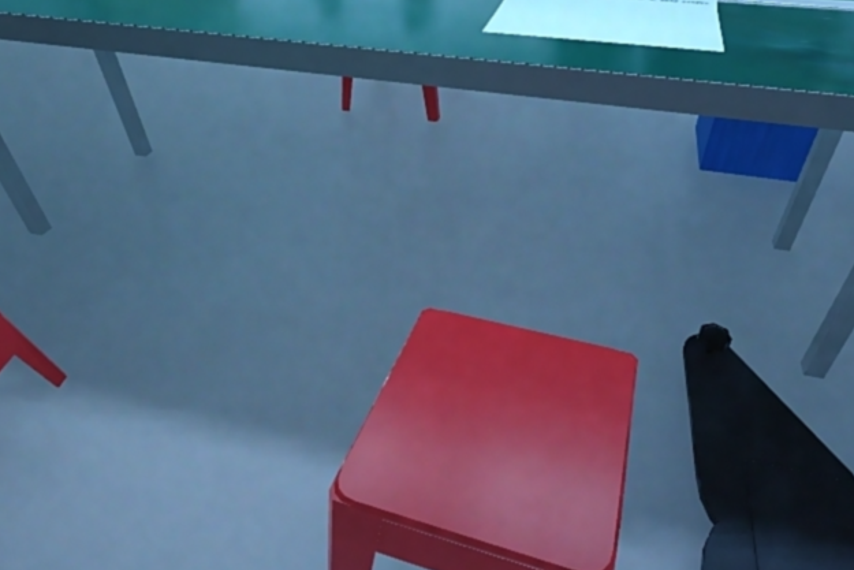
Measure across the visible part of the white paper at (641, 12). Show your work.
Actual span ≈ 29.6 cm
Endpoints: (502, 1), (718, 19)
Span in the image = √((718 − 502)² + (19 − 1)²) = 217 px
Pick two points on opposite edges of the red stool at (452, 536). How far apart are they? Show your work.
Actual span ≈ 28.6 cm
Endpoints: (328, 523), (616, 555)
Span in the image = √((616 − 328)² + (555 − 523)²) = 290 px
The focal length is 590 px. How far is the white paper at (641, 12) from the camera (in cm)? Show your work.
Depth = focal length × actual span ÷ span in the image = 590 × 29.6 ÷ 217 = 80.5 cm
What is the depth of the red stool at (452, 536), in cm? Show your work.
Depth = focal length × actual span ÷ span in the image = 590 × 28.6 ÷ 290 = 58.2 cm
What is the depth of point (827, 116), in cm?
63.7
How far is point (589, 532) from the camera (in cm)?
55.6
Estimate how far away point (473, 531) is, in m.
0.56
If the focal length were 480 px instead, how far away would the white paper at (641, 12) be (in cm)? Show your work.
Depth = focal length × actual span ÷ span in the image = 480 × 29.6 ÷ 217 = 65.5 cm
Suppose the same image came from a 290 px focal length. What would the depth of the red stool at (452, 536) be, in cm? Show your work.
Depth = focal length × actual span ÷ span in the image = 290 × 28.6 ÷ 290 = 28.6 cm
